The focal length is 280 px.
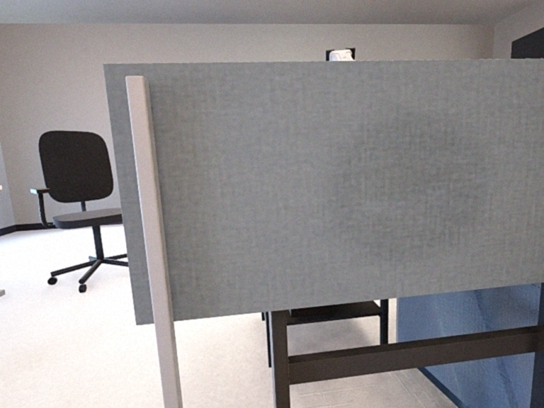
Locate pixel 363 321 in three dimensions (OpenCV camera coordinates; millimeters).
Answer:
(445, 573, 1378)

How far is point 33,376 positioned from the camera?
111.3 cm

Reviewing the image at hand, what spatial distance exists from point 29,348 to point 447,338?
1683 mm

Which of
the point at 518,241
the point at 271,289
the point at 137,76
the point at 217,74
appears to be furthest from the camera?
the point at 518,241

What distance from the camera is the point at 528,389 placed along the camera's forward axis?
67.2cm

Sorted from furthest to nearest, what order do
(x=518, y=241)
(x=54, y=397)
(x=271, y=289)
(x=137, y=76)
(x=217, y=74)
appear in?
(x=54, y=397) → (x=518, y=241) → (x=271, y=289) → (x=217, y=74) → (x=137, y=76)

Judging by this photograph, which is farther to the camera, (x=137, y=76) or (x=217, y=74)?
(x=217, y=74)

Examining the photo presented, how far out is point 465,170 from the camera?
15.69 inches

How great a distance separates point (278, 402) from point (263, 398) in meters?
0.608

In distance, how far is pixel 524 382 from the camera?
680 millimetres

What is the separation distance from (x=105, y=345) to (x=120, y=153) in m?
1.316

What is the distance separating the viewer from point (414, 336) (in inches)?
41.47

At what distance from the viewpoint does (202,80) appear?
0.343 m

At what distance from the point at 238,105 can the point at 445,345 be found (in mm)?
522

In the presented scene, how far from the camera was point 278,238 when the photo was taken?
1.250 ft

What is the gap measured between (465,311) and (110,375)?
4.189ft

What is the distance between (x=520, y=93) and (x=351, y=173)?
10.38 inches

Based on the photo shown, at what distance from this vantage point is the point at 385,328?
112.9 cm

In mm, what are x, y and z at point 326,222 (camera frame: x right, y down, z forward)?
(75, 26, 386)

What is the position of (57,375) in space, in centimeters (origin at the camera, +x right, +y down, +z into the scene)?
(-84.4, 67.7, 111.0)

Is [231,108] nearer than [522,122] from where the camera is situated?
Yes

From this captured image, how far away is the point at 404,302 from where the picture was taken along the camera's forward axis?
1.093 meters

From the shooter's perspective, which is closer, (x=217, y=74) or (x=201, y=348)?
(x=217, y=74)
